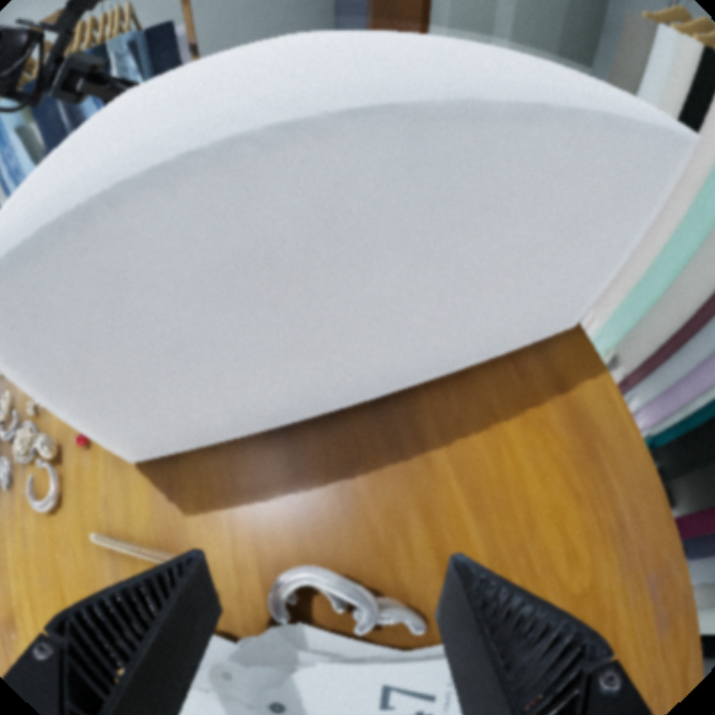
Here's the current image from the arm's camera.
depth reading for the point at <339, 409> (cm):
16.5
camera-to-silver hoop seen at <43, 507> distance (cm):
11.6
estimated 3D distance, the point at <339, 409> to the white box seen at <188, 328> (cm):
9.6
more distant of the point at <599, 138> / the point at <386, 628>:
point at <386, 628>
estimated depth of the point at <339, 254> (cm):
7.9
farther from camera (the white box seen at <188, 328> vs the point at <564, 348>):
point at <564, 348>
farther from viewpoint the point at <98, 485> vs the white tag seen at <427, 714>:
point at <98, 485>
